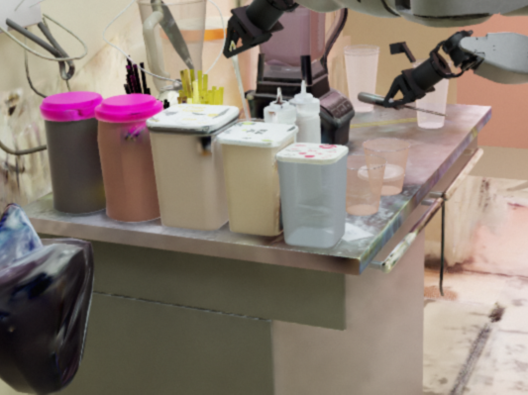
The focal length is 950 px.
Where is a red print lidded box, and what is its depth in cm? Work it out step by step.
Location: (315, 223)
Edge pixels: (281, 205), (345, 200)
Apparent size = sqrt((345 - 281)**2 + (205 - 200)**2) = 64 px
Actual size ~ 11.4 cm
Depth = focal length * actual size / apparent size = 950 * 11.4 / 64 = 169.2 cm
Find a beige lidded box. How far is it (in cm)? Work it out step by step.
Location: (203, 189)
Edge pixels: (193, 128), (204, 230)
Apparent size = sqrt((204 - 193)**2 + (230 - 128)**2) = 103 px
Actual size ~ 19.2 cm
Depth = focal length * actual size / apparent size = 950 * 19.2 / 103 = 177.1 cm
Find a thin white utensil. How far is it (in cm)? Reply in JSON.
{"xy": [235, 62], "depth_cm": 179.4}
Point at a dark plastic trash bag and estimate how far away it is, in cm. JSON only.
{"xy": [28, 337], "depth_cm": 150.1}
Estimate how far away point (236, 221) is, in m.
1.703
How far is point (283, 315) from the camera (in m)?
1.698
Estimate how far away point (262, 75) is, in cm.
213.7
